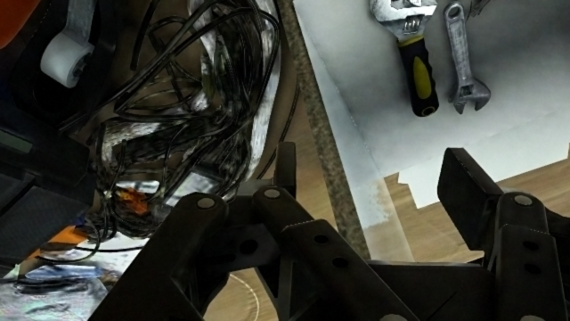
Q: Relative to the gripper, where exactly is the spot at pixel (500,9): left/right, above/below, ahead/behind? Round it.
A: right 16 centimeters, up 2 centimeters and forward 26 centimeters
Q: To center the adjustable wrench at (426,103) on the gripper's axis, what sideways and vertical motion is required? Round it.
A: right 11 centimeters and down 7 centimeters
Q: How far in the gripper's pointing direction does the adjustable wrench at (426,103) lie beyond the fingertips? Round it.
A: 27 centimeters
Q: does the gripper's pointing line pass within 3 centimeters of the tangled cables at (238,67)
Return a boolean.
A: false
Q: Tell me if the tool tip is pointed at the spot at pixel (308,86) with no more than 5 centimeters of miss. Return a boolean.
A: true
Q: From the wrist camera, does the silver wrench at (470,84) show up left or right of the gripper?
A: right
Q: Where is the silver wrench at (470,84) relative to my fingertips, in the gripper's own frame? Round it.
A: right 16 centimeters, down 5 centimeters and forward 28 centimeters
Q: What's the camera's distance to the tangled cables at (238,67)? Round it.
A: 40 centimeters
